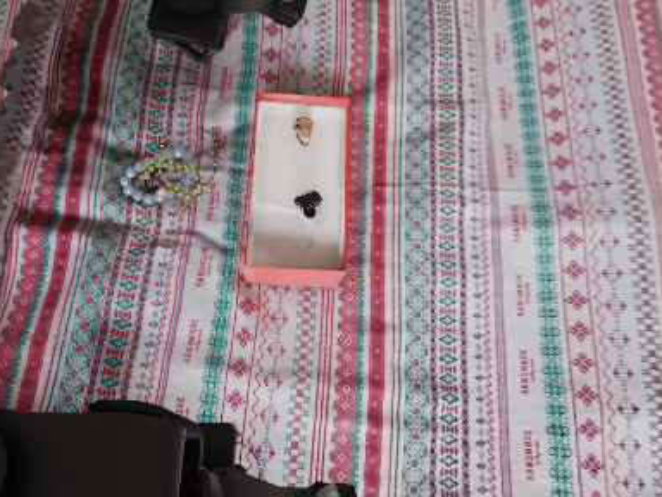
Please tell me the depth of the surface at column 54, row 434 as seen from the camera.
8.9 in.

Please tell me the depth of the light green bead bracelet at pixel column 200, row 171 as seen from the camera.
22.0 in.

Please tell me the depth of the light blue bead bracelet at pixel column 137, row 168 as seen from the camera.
21.6 in.

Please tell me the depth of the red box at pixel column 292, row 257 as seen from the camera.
20.2 in.

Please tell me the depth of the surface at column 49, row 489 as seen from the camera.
8.4 in.

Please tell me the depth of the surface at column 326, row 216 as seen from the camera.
20.9 in.

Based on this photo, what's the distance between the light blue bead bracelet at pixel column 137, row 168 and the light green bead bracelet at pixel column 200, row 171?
2.6 in.

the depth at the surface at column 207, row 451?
12.9 in.

